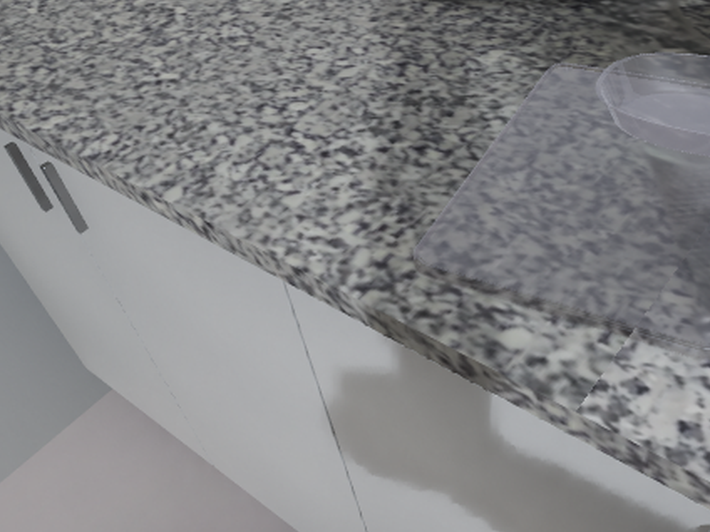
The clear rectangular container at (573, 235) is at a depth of 492 mm.
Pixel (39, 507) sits 1484 mm from the camera.
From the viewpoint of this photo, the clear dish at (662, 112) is 573 mm away.
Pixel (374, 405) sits 673 mm from the camera.
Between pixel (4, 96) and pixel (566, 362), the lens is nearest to pixel (566, 362).
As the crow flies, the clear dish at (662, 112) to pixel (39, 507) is 1399 mm.
